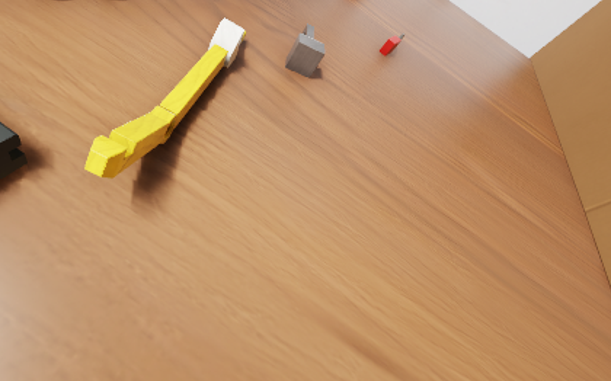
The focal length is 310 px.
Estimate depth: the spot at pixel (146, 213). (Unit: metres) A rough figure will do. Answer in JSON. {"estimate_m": 0.13}
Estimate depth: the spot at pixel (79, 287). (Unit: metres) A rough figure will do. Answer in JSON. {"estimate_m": 0.10}
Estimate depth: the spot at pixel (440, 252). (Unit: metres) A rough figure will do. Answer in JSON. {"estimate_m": 0.22}
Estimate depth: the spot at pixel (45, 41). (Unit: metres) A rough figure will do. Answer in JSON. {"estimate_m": 0.14}
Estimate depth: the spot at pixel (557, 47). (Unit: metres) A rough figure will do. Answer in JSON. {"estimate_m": 0.60}
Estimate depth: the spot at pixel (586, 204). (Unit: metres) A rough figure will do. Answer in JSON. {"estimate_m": 0.36}
